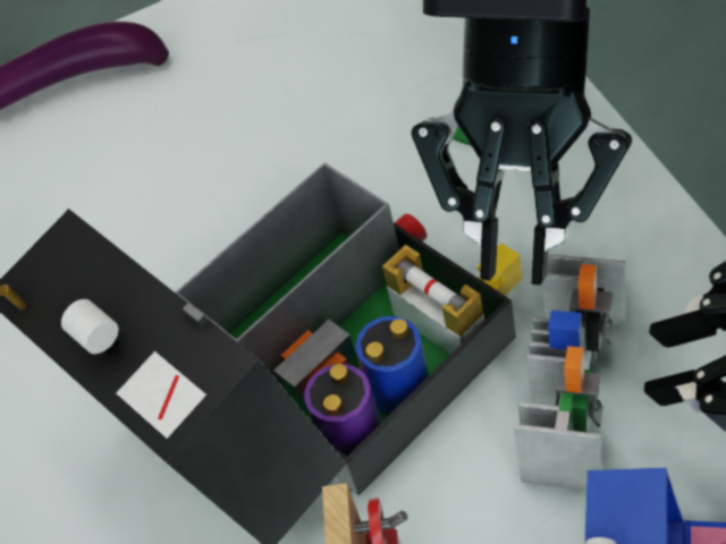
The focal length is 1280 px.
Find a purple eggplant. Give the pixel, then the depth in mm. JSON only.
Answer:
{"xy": [16, 76], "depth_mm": 1150}

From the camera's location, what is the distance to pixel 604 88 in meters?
2.08

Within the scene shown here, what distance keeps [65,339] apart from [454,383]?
28.8 cm

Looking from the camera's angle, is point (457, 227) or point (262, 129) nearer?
point (457, 227)

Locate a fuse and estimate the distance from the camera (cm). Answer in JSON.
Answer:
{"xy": [424, 280], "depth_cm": 91.0}

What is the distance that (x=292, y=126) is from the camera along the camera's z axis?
3.661ft

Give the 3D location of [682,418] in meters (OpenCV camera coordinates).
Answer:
(0.221, 0.102, 0.887)

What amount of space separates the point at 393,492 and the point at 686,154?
4.016ft

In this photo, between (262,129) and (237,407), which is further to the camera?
(262,129)

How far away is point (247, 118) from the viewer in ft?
3.71

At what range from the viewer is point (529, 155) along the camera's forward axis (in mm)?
790

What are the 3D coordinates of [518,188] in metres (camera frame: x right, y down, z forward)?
(0.126, -0.067, 1.033)

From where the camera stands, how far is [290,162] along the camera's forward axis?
1.09m

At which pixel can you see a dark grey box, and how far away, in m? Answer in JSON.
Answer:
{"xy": [267, 364], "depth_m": 0.922}

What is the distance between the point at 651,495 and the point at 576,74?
25.5 cm

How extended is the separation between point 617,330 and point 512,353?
0.08 meters

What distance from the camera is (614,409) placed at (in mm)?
899

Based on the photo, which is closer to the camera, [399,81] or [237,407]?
[237,407]

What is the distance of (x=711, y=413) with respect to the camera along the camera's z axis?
2.434 ft

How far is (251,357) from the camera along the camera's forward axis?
712 millimetres
